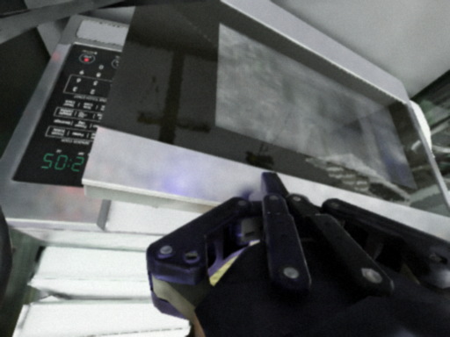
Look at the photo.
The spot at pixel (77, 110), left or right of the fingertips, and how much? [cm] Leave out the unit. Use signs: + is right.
-19.7
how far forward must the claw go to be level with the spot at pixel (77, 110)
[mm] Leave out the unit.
121
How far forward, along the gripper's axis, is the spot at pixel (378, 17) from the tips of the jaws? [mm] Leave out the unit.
250
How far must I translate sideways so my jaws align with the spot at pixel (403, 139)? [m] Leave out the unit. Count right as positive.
0.233
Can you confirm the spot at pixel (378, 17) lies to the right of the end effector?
yep
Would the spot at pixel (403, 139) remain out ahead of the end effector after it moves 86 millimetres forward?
yep
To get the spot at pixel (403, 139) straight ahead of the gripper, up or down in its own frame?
down
